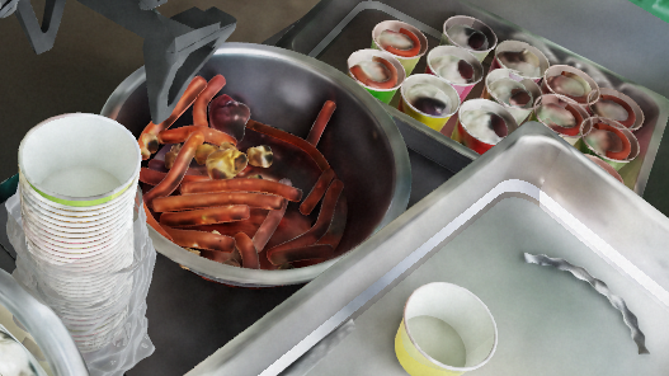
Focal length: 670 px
[INFO] gripper opening for the paper cup at pixel (447,348) (inches): 3.8
[INFO] depth reading for the paper cup at pixel (447,348) (inches): 25.9
